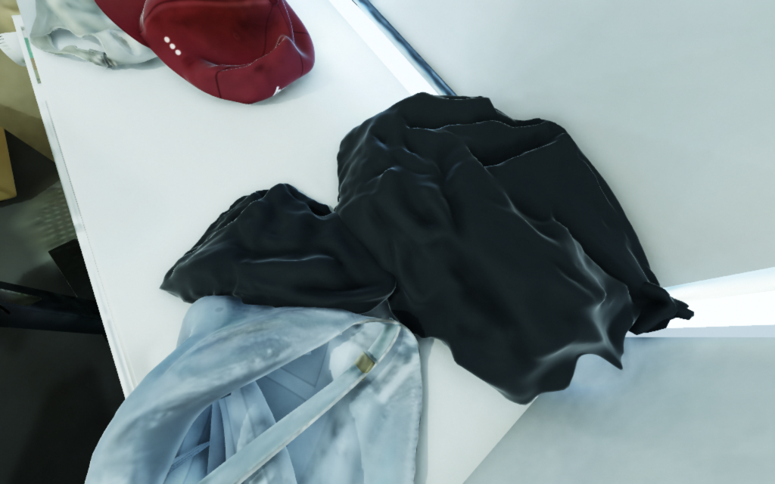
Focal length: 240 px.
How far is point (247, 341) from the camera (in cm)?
14.5
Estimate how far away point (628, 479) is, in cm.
13.1
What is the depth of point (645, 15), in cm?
17.0
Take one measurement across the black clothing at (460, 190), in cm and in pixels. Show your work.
Physical size ~ 26.3 cm
Edge pixels: (416, 334), (489, 97)
Size in pixels = sqrt((489 - 416)**2 + (334 - 97)**2) = 248 px
